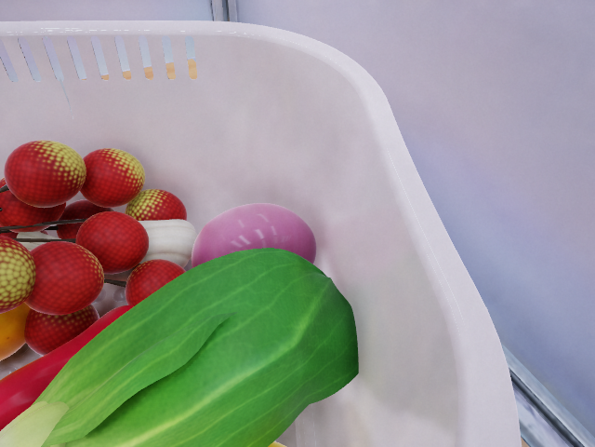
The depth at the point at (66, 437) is 15.6 cm.
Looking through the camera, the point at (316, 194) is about 26.1 cm away.
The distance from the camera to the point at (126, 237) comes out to 24.2 cm.
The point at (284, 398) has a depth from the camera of 16.1 cm.
